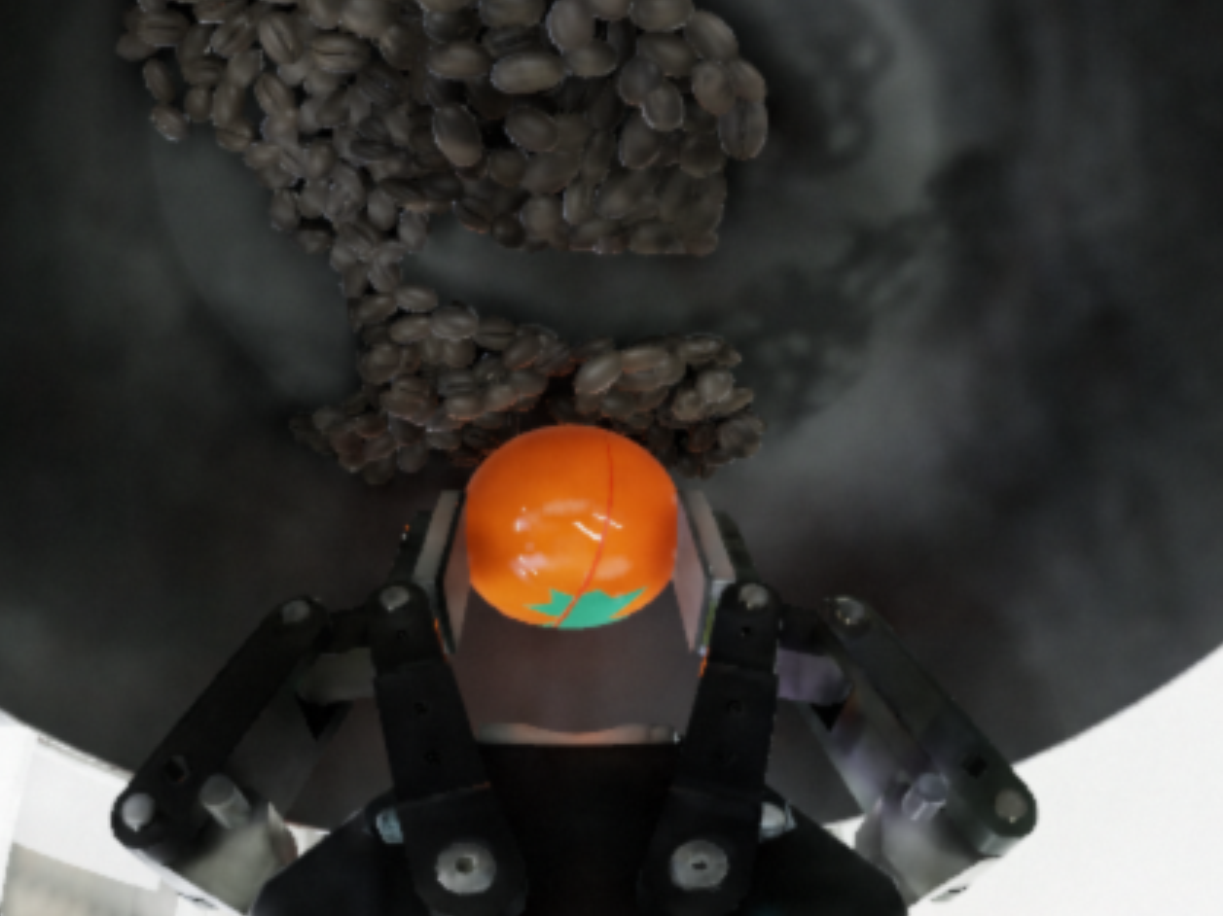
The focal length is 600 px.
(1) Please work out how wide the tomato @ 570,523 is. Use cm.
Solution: 4.8
